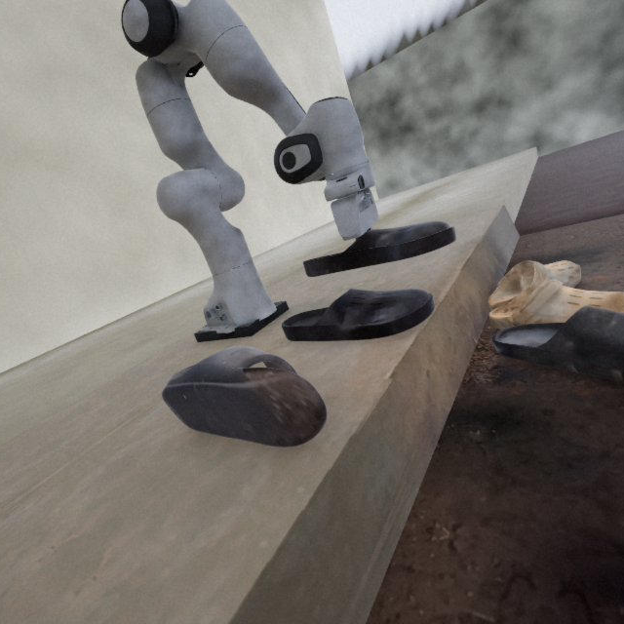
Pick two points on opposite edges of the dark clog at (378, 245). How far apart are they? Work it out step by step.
Real size ≈ 30.3 cm
Edges: (305, 260), (455, 231)
Size in pixels = √((455 - 305)² + (260 - 231)²) = 153 px
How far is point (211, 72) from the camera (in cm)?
74.3
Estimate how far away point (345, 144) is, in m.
0.67
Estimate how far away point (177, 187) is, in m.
0.79
